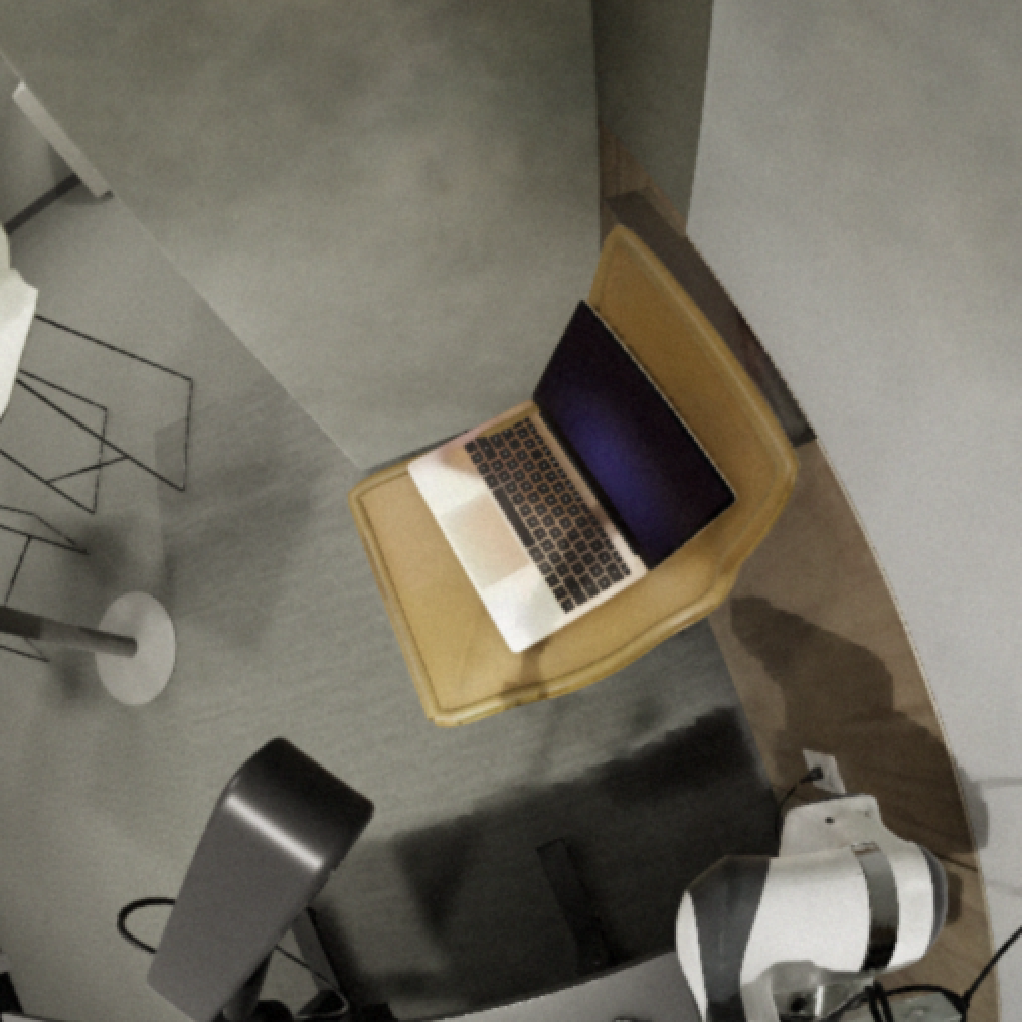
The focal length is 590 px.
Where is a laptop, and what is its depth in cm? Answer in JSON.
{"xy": [618, 473], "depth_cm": 74.3}
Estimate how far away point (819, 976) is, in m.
0.211
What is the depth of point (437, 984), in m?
1.148
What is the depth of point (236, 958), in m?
0.123
